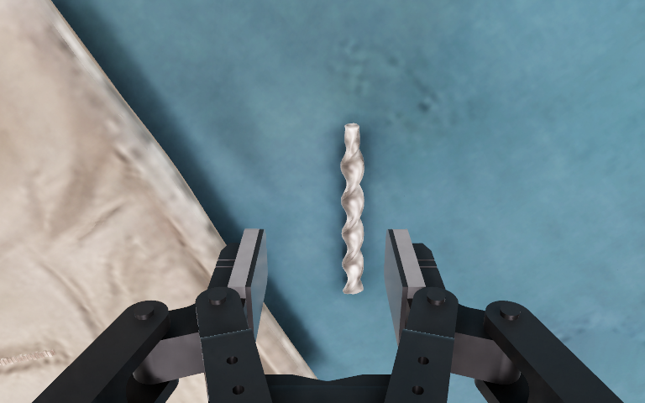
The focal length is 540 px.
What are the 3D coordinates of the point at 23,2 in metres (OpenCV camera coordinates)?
(-0.094, -0.062, 0.171)

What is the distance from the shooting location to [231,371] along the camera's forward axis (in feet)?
0.380

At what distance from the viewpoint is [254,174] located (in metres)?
0.223

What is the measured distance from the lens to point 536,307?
0.254 metres

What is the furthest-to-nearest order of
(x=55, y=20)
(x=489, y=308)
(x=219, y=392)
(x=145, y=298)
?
(x=145, y=298)
(x=55, y=20)
(x=489, y=308)
(x=219, y=392)

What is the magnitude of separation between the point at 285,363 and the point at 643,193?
0.168 m

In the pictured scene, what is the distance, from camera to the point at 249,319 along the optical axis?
159mm

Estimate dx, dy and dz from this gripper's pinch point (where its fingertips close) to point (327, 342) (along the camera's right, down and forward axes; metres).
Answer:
(0.002, 0.049, 0.076)

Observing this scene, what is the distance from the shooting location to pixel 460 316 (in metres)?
0.148

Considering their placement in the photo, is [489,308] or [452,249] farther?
[452,249]

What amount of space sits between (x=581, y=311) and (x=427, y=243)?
0.084 m

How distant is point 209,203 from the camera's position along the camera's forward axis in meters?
0.229

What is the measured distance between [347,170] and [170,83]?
7.5 centimetres

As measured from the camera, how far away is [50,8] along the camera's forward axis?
0.576 feet

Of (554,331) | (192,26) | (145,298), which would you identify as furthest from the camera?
(554,331)

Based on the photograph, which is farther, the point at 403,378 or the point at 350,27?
the point at 350,27

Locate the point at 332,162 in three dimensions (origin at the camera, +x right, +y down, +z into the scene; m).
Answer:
(0.004, -0.016, 0.221)

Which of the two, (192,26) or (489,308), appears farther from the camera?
(192,26)

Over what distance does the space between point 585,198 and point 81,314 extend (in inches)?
8.51

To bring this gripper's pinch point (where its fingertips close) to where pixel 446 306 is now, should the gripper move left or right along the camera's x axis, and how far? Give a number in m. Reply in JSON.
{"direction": "right", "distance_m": 0.032}

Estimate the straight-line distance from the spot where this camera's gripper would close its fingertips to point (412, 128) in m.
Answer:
0.065

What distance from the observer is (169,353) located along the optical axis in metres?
0.142

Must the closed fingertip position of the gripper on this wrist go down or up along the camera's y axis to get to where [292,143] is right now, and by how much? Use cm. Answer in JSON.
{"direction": "up", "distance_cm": 4.3}

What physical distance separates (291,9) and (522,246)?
14.0 cm

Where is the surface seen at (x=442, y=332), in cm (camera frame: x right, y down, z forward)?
(3.0, 3.2, 13.5)

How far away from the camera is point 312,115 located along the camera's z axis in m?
0.212

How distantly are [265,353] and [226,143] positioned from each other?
92 millimetres
